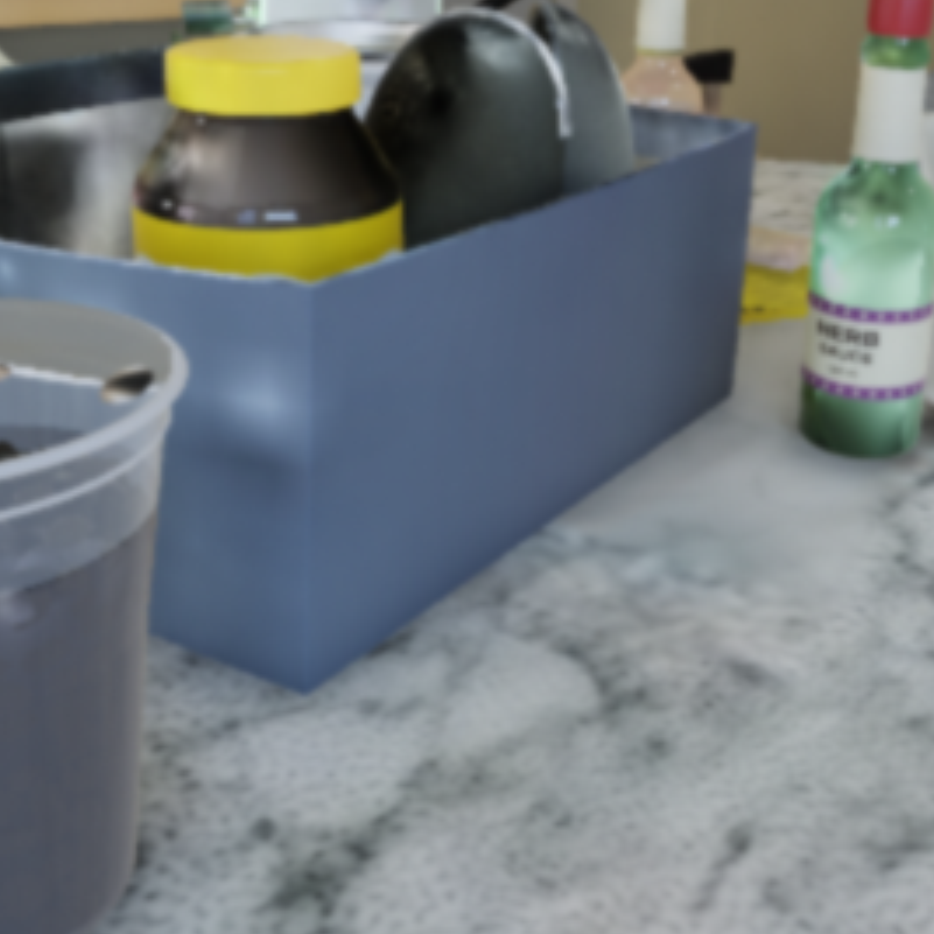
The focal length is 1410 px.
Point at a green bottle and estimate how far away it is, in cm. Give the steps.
Position in the image: (848, 295)
Endpoints: (853, 457), (899, 39)
Size in the image = sqrt((899 - 853)^2 + (457 - 39)^2) = 421 px
True size: about 15.8 cm
Depth = focal length * true size / size in the image = 1410 * 15.8 / 421 = 52.9 cm
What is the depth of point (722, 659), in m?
0.409
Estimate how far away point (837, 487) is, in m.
0.521
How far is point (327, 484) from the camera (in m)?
0.368
